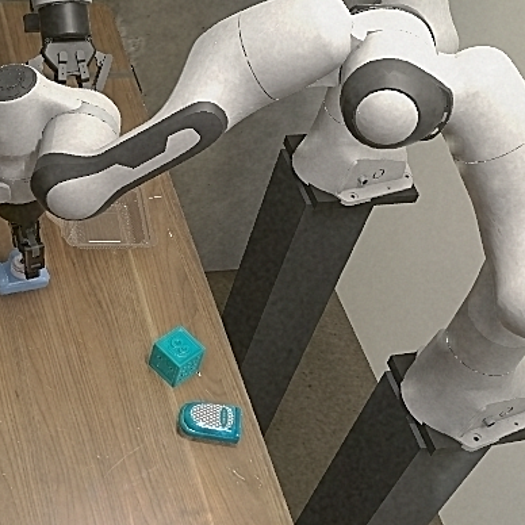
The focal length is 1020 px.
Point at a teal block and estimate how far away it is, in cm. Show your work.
Position in the image: (177, 347)
Endpoints: (158, 374), (194, 338)
Span in pixels = √((194 − 158)² + (374 − 338)²) = 51 px
True span ≈ 7.6 cm
Distance = focal length × true span ÷ span in pixels = 1020 × 7.6 ÷ 51 = 152.0 cm
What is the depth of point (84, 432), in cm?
141.2
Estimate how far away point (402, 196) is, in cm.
182.9
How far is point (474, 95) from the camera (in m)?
1.135
